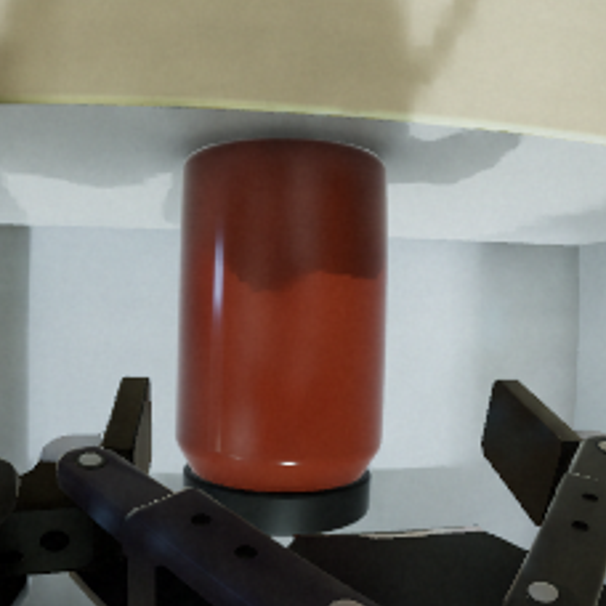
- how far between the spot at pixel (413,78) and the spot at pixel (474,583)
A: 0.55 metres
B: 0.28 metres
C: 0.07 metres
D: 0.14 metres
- D
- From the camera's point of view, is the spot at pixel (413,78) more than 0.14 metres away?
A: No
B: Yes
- B
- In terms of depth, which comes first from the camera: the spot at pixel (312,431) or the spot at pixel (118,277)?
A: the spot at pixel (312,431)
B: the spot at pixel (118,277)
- A
